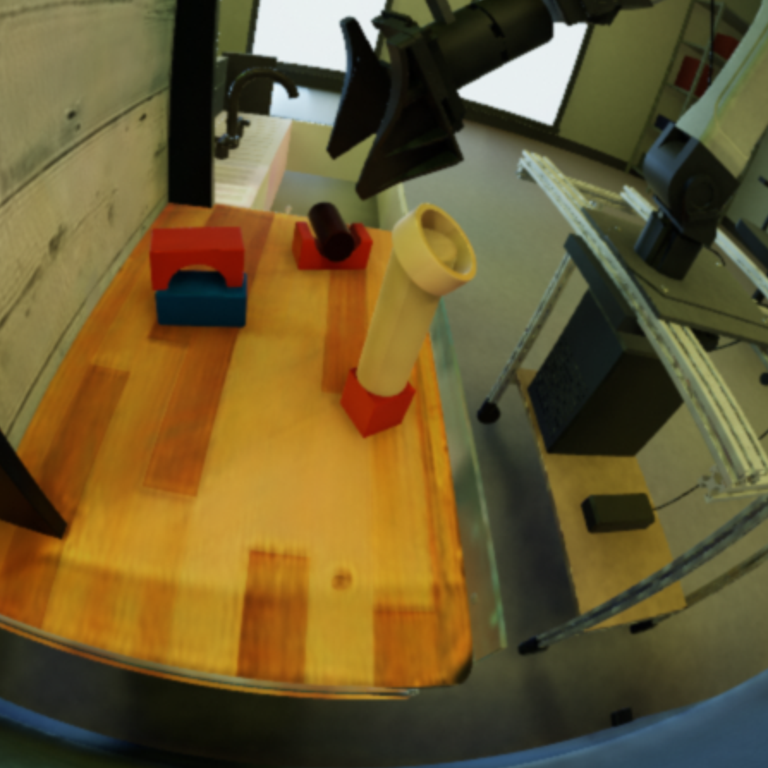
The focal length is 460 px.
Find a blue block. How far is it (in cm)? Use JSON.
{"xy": [205, 298], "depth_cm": 28.8}
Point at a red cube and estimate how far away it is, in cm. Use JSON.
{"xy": [371, 409], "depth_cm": 24.7}
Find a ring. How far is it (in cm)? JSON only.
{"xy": [420, 260], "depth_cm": 18.6}
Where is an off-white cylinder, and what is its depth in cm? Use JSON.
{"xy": [384, 361], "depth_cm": 23.2}
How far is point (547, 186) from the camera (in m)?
0.550
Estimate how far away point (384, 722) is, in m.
0.512
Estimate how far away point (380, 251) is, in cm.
42.5
